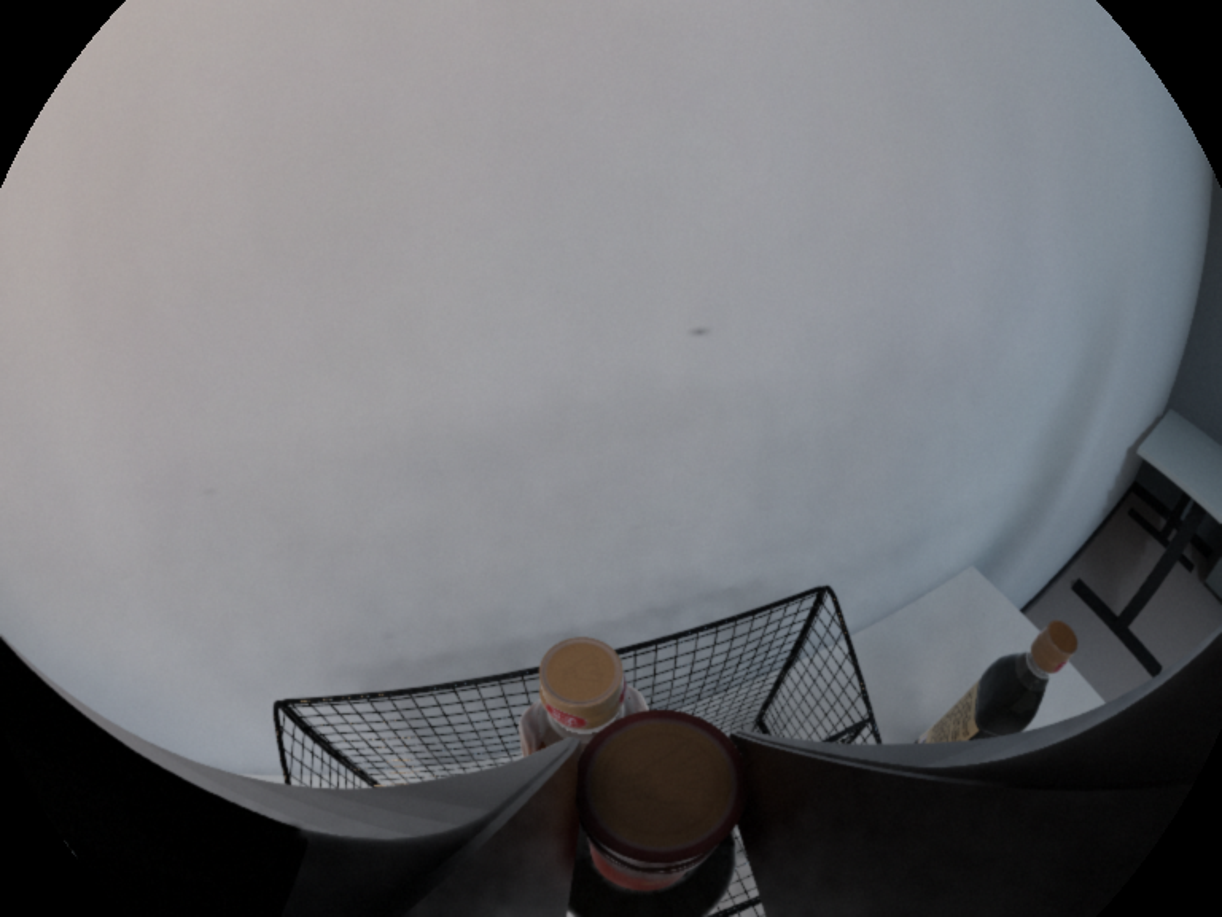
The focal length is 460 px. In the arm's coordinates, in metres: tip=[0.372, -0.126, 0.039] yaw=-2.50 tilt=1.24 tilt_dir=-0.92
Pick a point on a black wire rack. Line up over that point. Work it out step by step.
Black wire rack: pixel (802, 636)
Going straight down, the gripper lands at: (646, 771)
Offset right in the picture ~ 0.129 m
Offset up in the picture ~ 0.146 m
Picture right, in the arm's axes = (cos(yaw), sin(yaw)) = (cos(-2.50), sin(-2.50)) = (-0.801, -0.598)
Picture up, in the arm's axes = (-sin(yaw), cos(yaw)) = (0.598, -0.801)
Move = offset right * picture right + offset up * picture up = 0.129 * (-0.801, -0.598) + 0.146 * (0.598, -0.801) = (-0.016, -0.194) m
Target = tip + move = (0.372, -0.126) + (-0.016, -0.194) = (0.356, -0.320) m
Distance to move = sqrt((-0.016)**2 + (-0.194)**2) = 0.195 m
Lined up already (within 0.02 m)? 0.195 >= 0.02, so no
